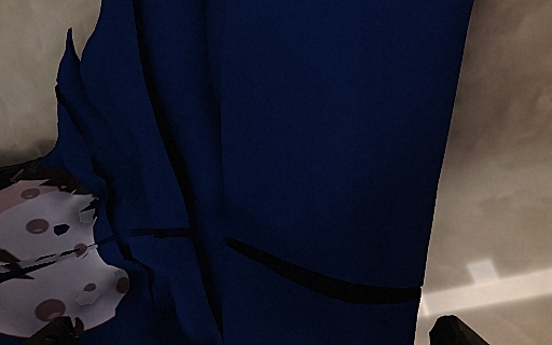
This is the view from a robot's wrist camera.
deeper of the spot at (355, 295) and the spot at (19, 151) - the spot at (19, 151)
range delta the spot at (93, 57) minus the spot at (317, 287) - 0.027m
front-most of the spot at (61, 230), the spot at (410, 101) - the spot at (410, 101)
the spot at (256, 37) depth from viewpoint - 0.089m
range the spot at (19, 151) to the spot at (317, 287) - 0.166m
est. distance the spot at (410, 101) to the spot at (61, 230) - 0.133m
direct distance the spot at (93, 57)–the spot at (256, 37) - 0.059m
